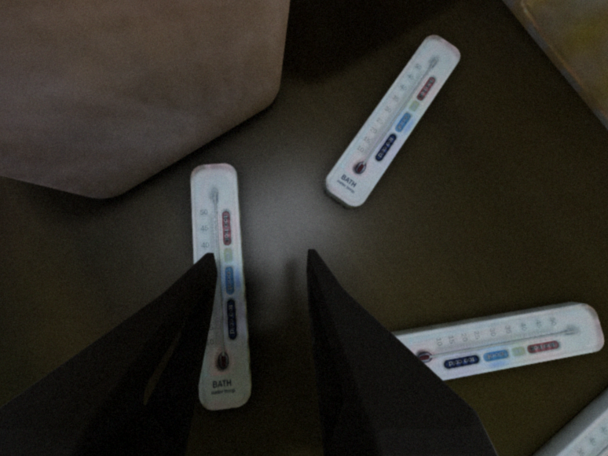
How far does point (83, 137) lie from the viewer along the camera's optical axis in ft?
0.312

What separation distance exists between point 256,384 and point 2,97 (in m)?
0.176

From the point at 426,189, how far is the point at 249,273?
0.135 m

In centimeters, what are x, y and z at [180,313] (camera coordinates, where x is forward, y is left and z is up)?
(8.1, 3.9, -2.5)

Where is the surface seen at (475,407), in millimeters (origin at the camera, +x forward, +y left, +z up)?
(189, -105, -110)

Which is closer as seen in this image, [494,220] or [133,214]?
[133,214]

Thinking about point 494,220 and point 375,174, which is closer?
point 375,174

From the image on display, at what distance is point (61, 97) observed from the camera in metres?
0.074

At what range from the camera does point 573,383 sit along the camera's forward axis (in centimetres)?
20.0

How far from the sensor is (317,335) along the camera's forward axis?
0.338 feet

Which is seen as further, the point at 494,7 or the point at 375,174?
the point at 494,7

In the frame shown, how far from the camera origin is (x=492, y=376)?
0.192 meters

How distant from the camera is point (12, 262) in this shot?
151 mm

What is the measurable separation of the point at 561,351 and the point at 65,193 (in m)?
0.329

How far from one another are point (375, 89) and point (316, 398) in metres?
0.211

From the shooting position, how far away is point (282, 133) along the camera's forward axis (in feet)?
0.595

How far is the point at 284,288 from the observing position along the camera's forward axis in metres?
0.175
